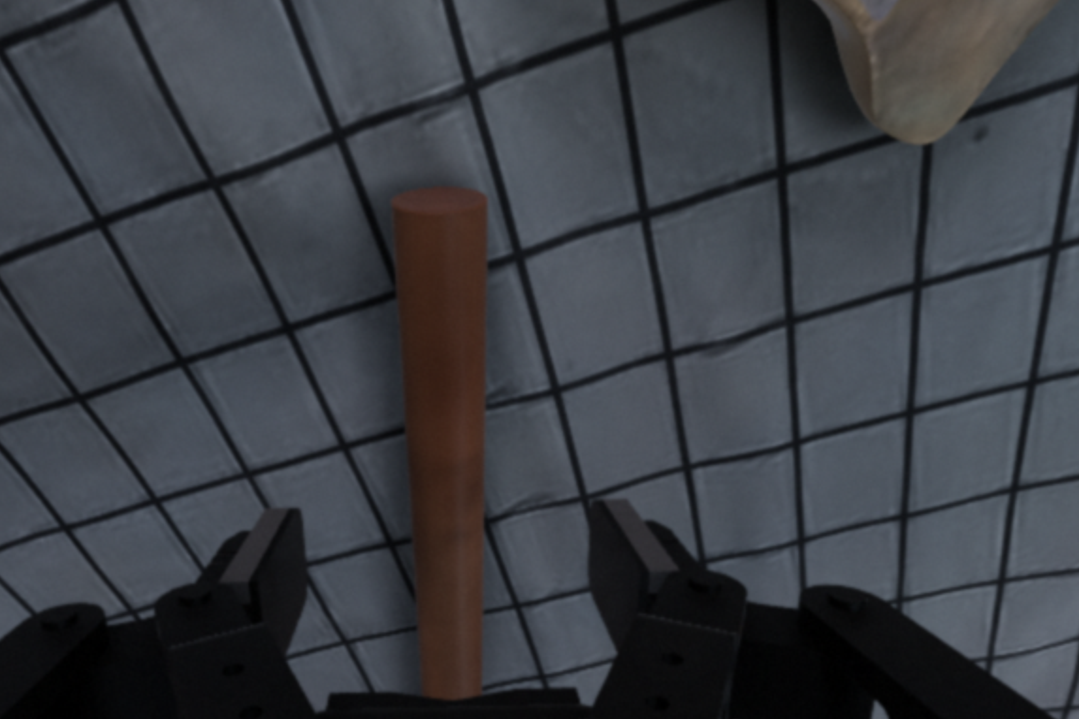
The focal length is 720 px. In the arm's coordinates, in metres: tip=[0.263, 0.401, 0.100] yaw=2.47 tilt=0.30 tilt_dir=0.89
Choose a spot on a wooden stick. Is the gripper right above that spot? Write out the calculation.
Wooden stick: at (432, 292)
Going straight down, the gripper lands at: (442, 395)
Gap right in the picture ≈ -0.003 m
Gap up in the picture ≈ 0.031 m
Picture right, in the arm's axes = (cos(yaw), sin(yaw)) = (cos(2.47), sin(2.47)) = (-0.783, 0.622)
Picture up, in the arm's axes = (-sin(yaw), cos(yaw)) = (-0.622, -0.783)
Move = gap right · picture right + gap up · picture up = -0.003 · (-0.783, 0.622) + 0.031 · (-0.622, -0.783) = (-0.017, -0.026) m
Goal = tip + move = (0.263, 0.401) + (-0.017, -0.026) = (0.246, 0.375) m
Length of the move = √((-0.017)² + (-0.026)²) = 0.031 m
Lined up (within 0.02 m)? 0.031 ≥ 0.02, so no
